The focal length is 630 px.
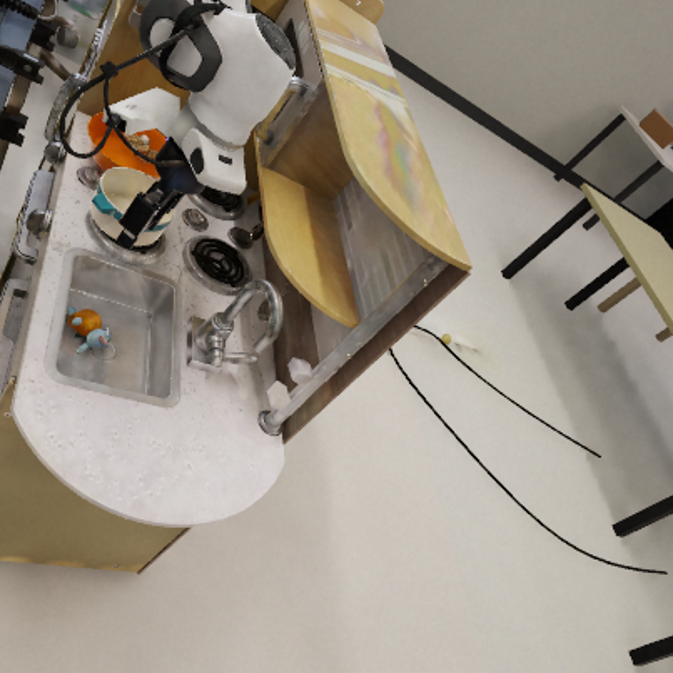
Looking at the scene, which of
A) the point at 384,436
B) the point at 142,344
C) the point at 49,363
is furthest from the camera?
the point at 384,436

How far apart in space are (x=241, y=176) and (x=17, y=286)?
0.470 metres

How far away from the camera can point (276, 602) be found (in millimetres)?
1462

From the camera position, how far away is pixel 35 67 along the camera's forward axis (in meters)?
0.829

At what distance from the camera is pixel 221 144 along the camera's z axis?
2.542 ft

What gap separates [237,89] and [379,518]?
136.9 cm

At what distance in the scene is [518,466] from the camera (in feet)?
7.858

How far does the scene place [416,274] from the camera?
76.9 cm

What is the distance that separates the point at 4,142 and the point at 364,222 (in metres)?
0.536

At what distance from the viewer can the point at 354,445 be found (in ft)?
6.333

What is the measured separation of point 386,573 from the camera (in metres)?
1.706

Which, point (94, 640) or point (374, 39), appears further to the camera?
point (94, 640)

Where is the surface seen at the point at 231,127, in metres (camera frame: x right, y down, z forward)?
(-0.128, -0.254, 0.764)

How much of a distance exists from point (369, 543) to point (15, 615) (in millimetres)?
892

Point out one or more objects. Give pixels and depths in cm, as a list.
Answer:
- blue orange plush toy [86,323]: 93.0 cm
- faucet [253,291]: 89.8 cm

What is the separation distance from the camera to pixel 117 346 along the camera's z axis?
0.989 metres

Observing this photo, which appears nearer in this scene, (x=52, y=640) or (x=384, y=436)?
(x=52, y=640)

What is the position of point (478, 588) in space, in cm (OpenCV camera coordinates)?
(41.7, 73.9, 188.0)
